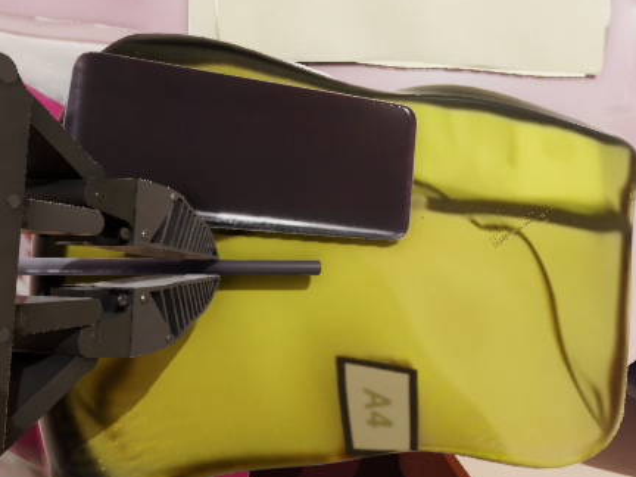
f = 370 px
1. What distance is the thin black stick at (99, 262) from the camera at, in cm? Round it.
18 centimeters.
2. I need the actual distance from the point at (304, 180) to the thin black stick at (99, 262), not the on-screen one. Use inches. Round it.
4 inches.
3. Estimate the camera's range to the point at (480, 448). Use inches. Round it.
9 inches.
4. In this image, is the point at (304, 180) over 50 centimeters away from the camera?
No.
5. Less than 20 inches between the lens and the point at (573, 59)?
Yes.
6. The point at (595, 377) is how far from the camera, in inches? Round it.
9 inches.
